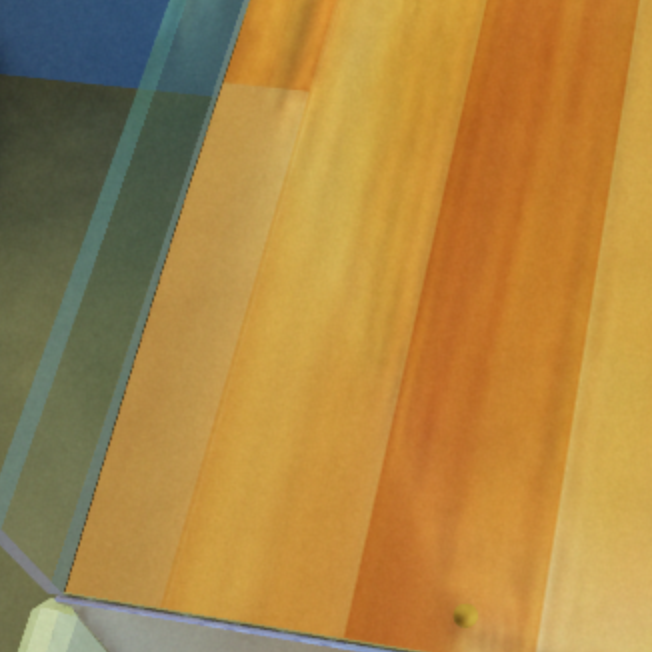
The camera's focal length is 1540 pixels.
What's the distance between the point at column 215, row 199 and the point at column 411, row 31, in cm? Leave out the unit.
5.3
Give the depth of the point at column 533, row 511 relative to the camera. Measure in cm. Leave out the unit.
25.3
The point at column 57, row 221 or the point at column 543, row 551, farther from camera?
point at column 57, row 221
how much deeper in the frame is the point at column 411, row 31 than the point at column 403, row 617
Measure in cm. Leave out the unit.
5.8
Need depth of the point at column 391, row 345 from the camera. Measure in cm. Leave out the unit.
27.2
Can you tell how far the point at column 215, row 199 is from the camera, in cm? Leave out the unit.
29.3
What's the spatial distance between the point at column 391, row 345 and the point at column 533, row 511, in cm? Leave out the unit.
4.0
